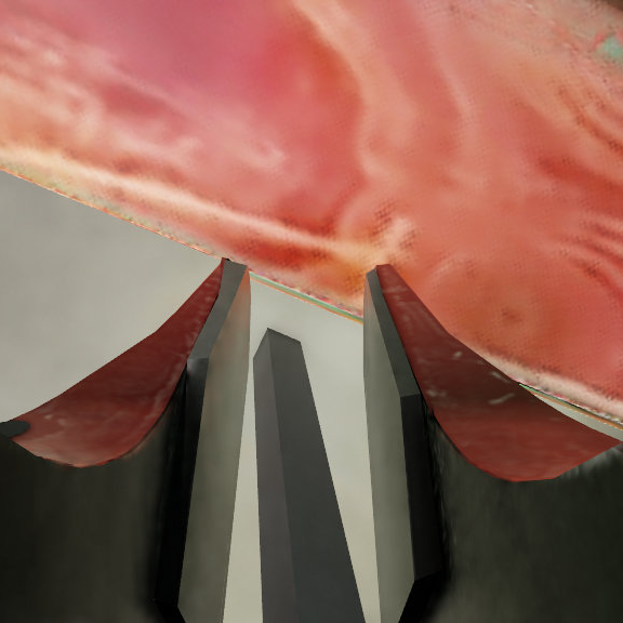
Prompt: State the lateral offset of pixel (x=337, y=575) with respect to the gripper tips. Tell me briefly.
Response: Roughly 3.4 cm to the right.

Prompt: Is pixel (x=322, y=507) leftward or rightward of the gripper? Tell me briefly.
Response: Easy: right.

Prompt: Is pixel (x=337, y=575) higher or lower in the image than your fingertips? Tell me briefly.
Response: In the image, pixel (x=337, y=575) appears lower than the fingertips.

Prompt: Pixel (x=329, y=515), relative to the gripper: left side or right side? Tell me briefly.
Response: Right, that's it.

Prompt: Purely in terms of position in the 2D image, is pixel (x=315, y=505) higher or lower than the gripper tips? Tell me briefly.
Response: Pixel (x=315, y=505) is lower in the 2D image.

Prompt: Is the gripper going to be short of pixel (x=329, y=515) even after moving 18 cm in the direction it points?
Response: nope

